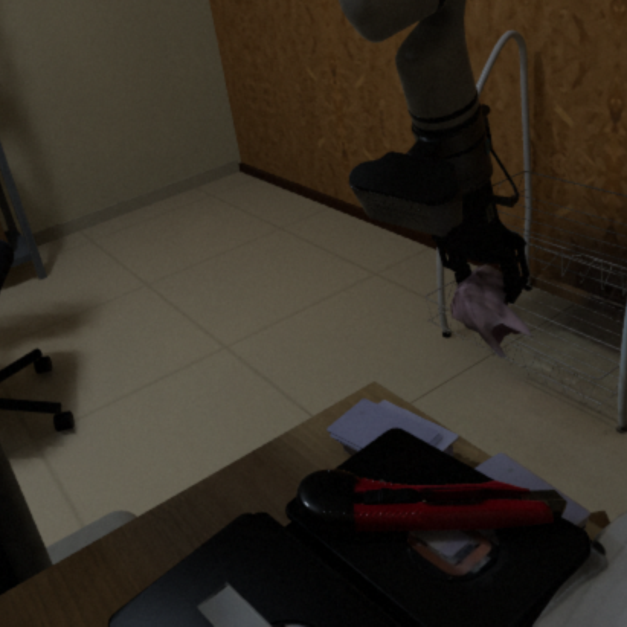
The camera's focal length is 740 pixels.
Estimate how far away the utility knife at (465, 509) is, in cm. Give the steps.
Physical span ≈ 15.1 cm
Opposite edges: (296, 497), (561, 517)
Span in the image = √((561 − 296)² + (517 − 497)²) = 266 px
Distance from the camera = focal length × physical span / span in the image = 740 × 15.1 / 266 = 42.0 cm
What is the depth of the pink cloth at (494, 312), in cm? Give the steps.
Physical span ≈ 7.6 cm
Opposite edges: (462, 280), (515, 334)
Span in the image = √((515 − 462)² + (334 − 280)²) = 76 px
Distance from the camera = focal length × physical span / span in the image = 740 × 7.6 / 76 = 74.0 cm
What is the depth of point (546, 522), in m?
0.413
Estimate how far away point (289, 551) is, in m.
0.417
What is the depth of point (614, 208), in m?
1.954
